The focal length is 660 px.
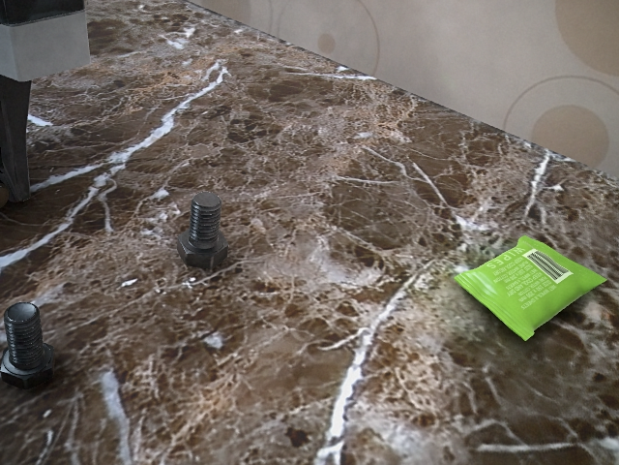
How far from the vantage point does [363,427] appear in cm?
25.7

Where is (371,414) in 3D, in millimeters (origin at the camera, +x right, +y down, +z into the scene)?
(25, 72, 263)

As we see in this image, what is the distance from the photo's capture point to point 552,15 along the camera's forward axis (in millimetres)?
487

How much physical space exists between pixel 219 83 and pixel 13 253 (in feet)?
0.690

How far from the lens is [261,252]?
12.94 inches

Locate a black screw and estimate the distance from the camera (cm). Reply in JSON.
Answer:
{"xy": [35, 357], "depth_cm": 24.2}

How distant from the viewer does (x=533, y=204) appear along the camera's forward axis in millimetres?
407

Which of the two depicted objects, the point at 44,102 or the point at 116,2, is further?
the point at 116,2

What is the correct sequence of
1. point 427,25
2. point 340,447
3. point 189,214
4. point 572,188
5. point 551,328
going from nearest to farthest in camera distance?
point 340,447 → point 551,328 → point 189,214 → point 572,188 → point 427,25

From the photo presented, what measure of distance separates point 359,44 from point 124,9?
19.8cm

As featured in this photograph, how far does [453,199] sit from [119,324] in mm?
212

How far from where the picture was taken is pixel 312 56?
1.724 feet

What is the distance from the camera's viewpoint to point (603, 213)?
0.413 metres

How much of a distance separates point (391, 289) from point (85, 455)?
0.159m

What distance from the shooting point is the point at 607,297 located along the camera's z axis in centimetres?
34.7

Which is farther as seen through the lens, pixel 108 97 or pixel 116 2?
pixel 116 2

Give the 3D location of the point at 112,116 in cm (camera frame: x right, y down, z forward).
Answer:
(-12.0, -7.0, 40.4)

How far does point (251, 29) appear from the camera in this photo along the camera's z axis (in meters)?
0.548

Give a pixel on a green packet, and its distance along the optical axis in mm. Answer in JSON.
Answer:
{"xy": [524, 302], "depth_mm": 315}
